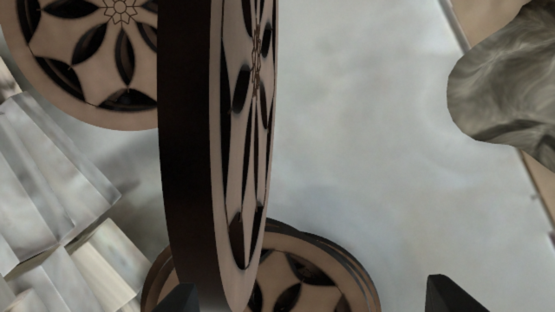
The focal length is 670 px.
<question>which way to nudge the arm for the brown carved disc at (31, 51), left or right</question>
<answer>left</answer>
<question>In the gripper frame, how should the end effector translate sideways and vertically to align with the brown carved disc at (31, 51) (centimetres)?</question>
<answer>14.3 centimetres to the left / 5.1 centimetres down</answer>
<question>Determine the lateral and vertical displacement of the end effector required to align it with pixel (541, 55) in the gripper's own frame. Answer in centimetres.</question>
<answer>15.5 centimetres to the right / 7.1 centimetres down</answer>
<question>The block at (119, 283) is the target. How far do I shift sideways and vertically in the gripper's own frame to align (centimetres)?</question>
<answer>10.7 centimetres to the left / 19.5 centimetres down</answer>
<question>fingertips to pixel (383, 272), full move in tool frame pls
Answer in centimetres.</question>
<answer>6.7 centimetres to the right / 22.7 centimetres down / 28.3 centimetres forward</answer>
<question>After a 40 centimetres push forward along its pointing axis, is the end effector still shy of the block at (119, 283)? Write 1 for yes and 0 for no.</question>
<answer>0</answer>
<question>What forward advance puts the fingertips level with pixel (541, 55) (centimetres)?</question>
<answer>30.3 centimetres</answer>
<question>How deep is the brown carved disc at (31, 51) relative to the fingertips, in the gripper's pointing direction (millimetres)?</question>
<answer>255 millimetres</answer>
